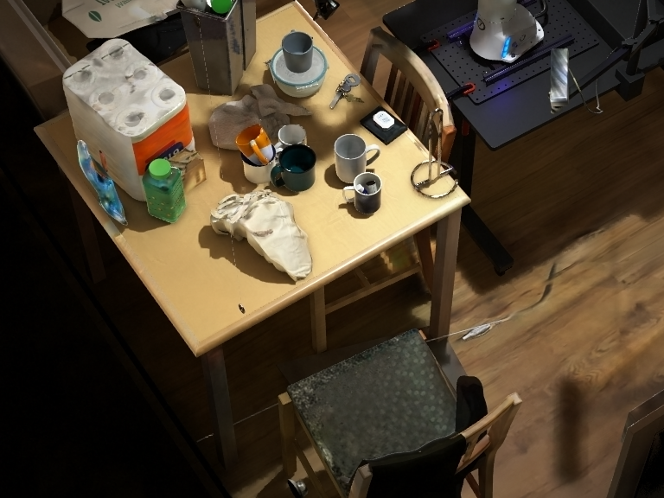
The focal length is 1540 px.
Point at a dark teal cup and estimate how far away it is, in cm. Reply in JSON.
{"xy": [298, 174], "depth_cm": 424.5}
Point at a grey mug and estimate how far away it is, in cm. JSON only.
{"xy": [296, 57], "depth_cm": 438.5}
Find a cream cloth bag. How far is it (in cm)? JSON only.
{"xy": [288, 245], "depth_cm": 414.3}
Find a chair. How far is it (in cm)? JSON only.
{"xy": [405, 58], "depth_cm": 447.6}
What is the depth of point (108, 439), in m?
4.76
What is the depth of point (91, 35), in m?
4.86
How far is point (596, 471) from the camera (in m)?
4.73
